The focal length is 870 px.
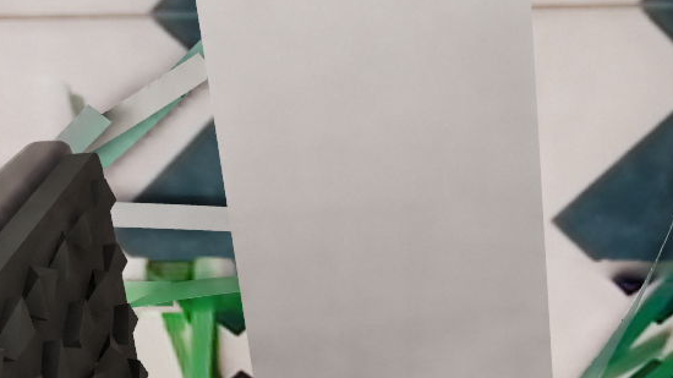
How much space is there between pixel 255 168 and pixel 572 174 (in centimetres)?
55.4

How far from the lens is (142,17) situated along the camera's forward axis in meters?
0.55

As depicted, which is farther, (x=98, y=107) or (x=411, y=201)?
(x=98, y=107)

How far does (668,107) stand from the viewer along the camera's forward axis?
1.823 ft

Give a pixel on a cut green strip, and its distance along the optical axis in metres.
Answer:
(602, 357), 0.626 metres

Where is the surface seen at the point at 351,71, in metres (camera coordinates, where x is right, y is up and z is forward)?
(0.001, 0.006, 0.047)

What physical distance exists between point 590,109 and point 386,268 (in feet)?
1.76

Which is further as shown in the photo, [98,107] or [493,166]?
[98,107]

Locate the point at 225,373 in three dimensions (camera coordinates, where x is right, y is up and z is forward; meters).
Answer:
(-0.080, -0.134, 0.655)

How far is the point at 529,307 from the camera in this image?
0.163ft

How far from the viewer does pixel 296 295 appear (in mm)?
52

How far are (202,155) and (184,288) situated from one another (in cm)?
9.8

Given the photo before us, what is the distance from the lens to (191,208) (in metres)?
0.58

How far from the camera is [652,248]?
60.0 centimetres

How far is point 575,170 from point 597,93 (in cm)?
5.6

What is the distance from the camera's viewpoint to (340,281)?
2.01 inches

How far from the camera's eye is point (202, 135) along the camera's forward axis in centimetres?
57.6
